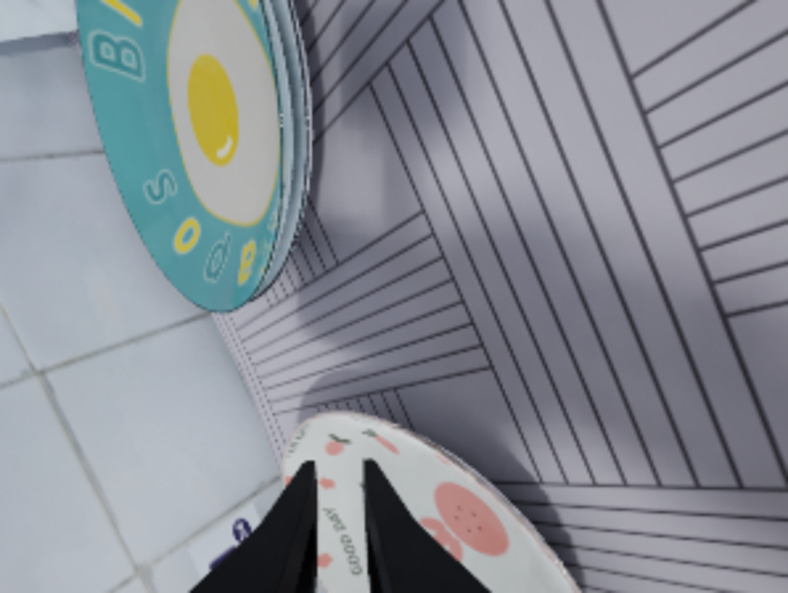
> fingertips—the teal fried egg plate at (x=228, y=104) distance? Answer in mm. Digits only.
186
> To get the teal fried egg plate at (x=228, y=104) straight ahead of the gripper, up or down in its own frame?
up
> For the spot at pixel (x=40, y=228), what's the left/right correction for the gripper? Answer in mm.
210 to the left
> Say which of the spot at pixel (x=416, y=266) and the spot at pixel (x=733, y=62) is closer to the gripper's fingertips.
spot at pixel (x=416, y=266)
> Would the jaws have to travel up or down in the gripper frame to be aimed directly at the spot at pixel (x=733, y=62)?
up
